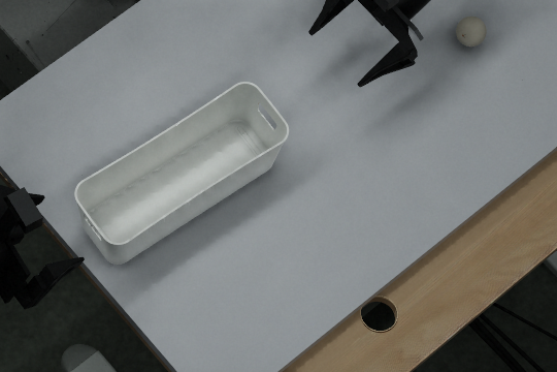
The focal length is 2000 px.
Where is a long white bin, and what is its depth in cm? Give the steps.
Position in the image: (174, 183)
Opposite edges: (86, 232), (277, 109)
Size in the image = sqrt((277 - 86)^2 + (232 - 109)^2) = 227 px
Physical size ≈ 28.3 cm
Distance = focal length * physical size / size in the image = 2000 * 28.3 / 227 = 249.3 cm
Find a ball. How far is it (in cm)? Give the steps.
Position in the image: (469, 29)
Opposite edges: (455, 31), (486, 31)
Size in the image = 486 - 455 = 31 px
Physical size ≈ 4.0 cm
Distance = focal length * physical size / size in the image = 2000 * 4.0 / 31 = 258.1 cm
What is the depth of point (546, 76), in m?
2.635
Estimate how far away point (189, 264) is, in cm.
249.0
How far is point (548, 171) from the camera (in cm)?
260.4
